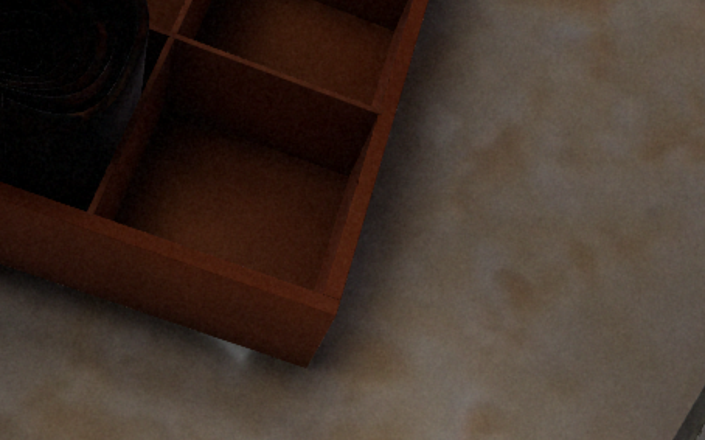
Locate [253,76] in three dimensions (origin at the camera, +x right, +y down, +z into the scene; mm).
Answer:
(-38, -55, 415)

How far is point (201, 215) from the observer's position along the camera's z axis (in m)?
0.426

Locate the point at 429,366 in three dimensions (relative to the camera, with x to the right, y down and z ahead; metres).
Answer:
(0.030, 0.057, 0.422)

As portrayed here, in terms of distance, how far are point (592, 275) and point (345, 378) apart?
124mm

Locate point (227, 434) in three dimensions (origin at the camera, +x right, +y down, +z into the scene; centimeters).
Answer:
(-4.5, 7.7, 38.8)

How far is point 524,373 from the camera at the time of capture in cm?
43.1

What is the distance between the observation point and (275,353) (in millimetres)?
403

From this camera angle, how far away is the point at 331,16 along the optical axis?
0.495m

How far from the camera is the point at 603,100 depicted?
1.692 feet

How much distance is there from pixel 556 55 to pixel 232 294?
0.759ft

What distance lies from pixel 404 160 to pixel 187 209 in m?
0.100

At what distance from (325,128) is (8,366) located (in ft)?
0.490

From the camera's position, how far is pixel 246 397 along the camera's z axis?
1.301 ft

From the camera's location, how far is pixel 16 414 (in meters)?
0.373

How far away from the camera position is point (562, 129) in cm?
50.0

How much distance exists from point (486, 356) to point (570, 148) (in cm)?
11.9

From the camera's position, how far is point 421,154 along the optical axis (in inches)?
18.59
